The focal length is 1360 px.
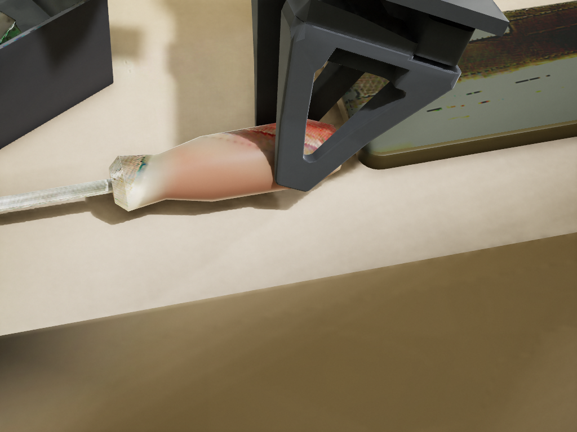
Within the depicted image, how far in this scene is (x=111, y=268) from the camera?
0.53 metres

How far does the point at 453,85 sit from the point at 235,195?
0.10 meters

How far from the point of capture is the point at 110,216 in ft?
1.77

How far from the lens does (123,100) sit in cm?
57.9

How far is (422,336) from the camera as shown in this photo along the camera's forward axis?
583 mm

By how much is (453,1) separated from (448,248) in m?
0.12

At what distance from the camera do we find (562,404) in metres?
0.67

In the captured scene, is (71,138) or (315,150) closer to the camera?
(315,150)

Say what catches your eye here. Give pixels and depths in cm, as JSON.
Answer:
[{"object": "red screwdriver", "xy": [221, 176], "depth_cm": 52.1}]

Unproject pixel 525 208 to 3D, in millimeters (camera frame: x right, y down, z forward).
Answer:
(96, -3, 554)

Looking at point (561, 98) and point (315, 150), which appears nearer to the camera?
point (315, 150)

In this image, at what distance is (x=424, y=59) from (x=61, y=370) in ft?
0.61

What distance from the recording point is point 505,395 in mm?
648

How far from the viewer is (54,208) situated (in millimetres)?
542

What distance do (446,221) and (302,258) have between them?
6.1 cm

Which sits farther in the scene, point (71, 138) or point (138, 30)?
point (138, 30)

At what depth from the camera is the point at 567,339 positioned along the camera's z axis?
24.34 inches

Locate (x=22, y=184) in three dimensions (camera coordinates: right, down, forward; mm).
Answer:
(-107, -13, 548)
